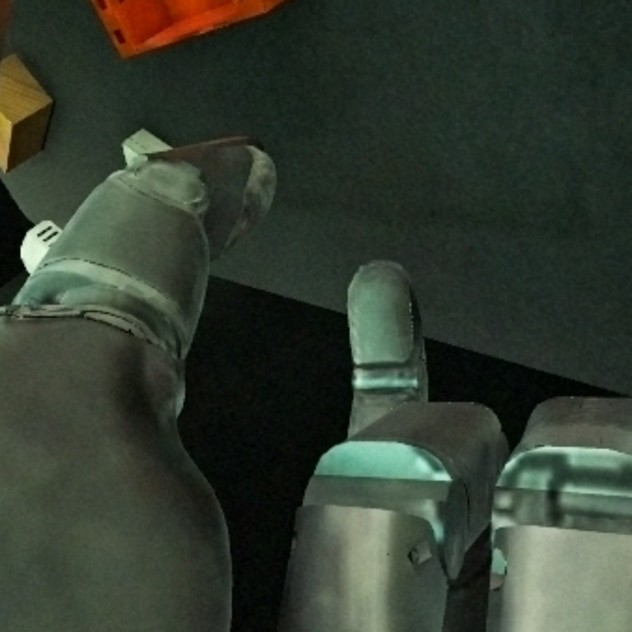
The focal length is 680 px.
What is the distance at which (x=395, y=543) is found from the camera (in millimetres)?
65

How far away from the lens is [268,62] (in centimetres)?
36.5

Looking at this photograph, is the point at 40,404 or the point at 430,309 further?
the point at 430,309

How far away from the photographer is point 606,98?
0.847 feet

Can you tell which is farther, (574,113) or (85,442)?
(574,113)

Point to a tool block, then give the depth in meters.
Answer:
[25,129], 0.584 meters

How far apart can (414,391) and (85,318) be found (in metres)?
0.090

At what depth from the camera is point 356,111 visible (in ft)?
1.134

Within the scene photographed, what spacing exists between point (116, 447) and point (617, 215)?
0.896ft

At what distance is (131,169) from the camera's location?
10.1 centimetres

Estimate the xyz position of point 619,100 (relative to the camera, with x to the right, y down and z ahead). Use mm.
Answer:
(108, -78, 256)

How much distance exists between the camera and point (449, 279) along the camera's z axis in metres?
0.383

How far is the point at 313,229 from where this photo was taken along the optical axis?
44.0cm

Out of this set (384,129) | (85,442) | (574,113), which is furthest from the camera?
(384,129)

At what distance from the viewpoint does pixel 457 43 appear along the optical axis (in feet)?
0.929

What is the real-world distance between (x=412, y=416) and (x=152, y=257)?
0.131ft

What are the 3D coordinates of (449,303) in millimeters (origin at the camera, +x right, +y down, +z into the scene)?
(74, -7, 396)

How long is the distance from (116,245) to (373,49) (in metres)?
0.259
